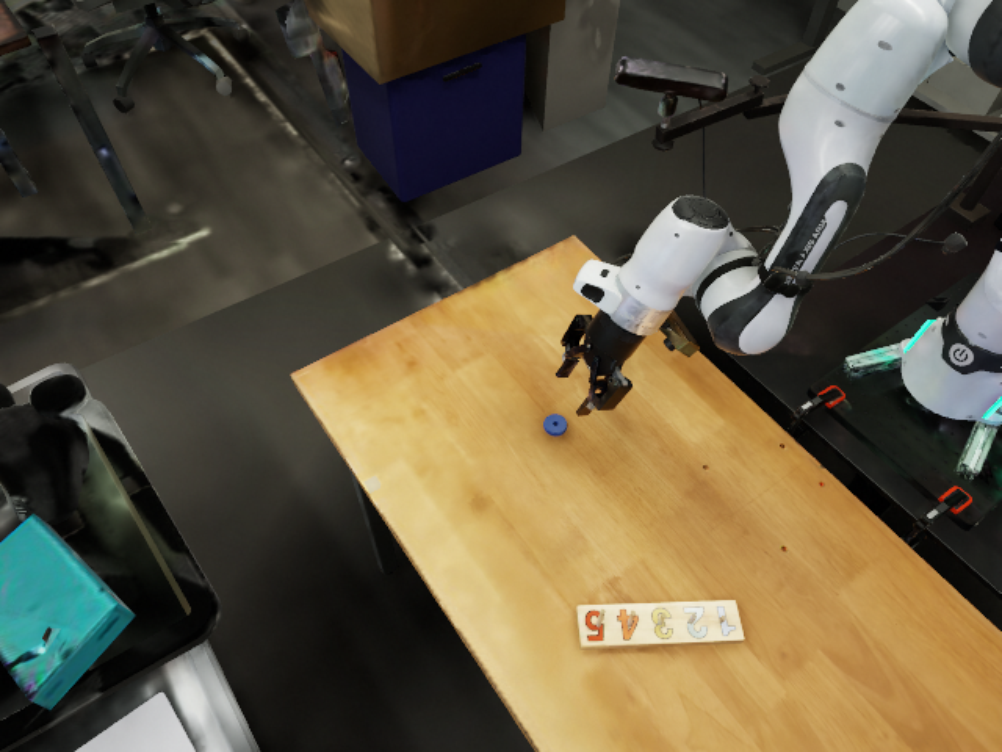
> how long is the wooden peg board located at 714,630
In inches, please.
8.5
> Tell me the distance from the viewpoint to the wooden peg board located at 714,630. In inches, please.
38.6
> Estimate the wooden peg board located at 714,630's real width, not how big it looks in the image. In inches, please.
2.2
